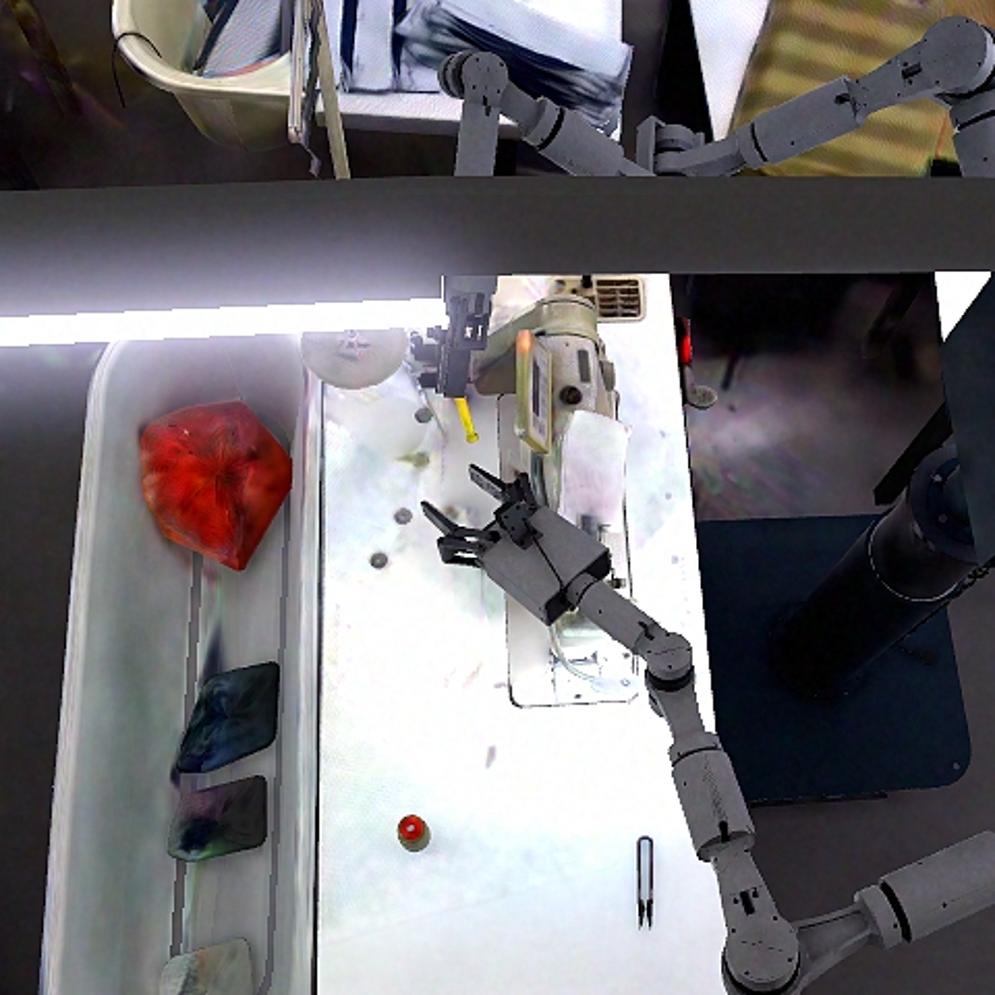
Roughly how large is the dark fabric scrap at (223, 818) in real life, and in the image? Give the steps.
Physical size ≈ 14.1 cm
Edges: (170, 831), (267, 809)
Size in pixels = √((267 − 170)² + (831 − 809)²) = 99 px
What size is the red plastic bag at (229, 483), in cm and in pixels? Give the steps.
Physical size ≈ 23.3 cm
Edges: (143, 433), (277, 511)
Size in pixels = √((277 − 143)² + (511 − 433)²) = 155 px
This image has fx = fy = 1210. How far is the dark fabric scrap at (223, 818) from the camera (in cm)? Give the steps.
Depth = focal length × physical size / size in pixels = 1210 × 14.1 / 99 = 172.3 cm
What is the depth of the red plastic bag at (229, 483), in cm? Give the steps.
Depth = focal length × physical size / size in pixels = 1210 × 23.3 / 155 = 181.9 cm
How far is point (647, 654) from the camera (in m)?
1.184
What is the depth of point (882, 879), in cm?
109.6
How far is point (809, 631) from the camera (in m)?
2.040
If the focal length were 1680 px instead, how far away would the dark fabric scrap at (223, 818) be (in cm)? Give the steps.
Depth = focal length × physical size / size in pixels = 1680 × 14.1 / 99 = 239.3 cm
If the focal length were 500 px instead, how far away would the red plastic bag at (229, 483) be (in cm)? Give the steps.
Depth = focal length × physical size / size in pixels = 500 × 23.3 / 155 = 75.2 cm
